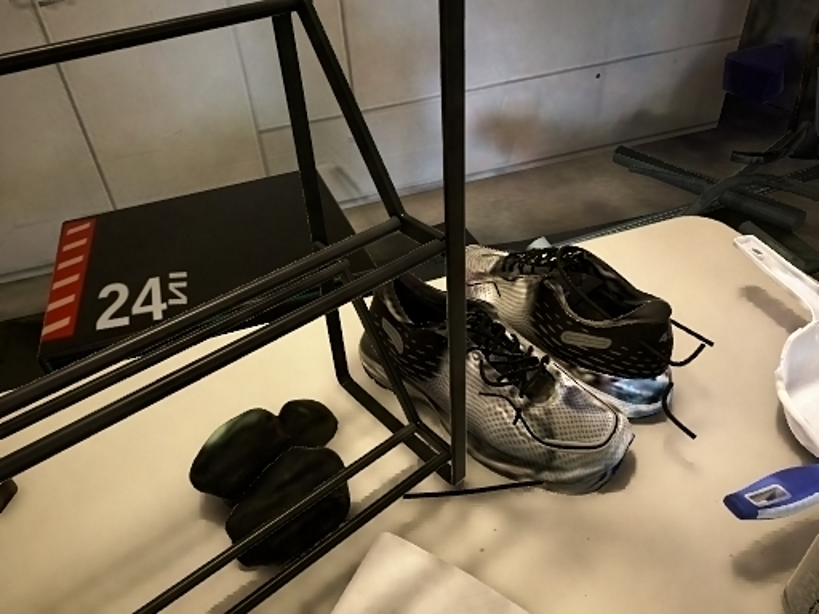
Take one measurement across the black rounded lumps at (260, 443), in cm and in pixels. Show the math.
Physical size ≈ 12.9 cm
Edge pixels: (195, 489), (320, 402)
Size in pixels = √((320 − 195)² + (489 − 402)²) = 152 px
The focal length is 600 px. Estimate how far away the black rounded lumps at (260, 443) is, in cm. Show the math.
Distance = focal length × physical size / size in pixels = 600 × 12.9 / 152 = 50.9 cm
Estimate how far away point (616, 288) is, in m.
0.567
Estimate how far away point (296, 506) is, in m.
0.452
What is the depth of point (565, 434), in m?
0.489
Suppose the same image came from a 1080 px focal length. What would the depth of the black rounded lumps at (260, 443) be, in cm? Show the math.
Distance = focal length × physical size / size in pixels = 1080 × 12.9 / 152 = 91.7 cm
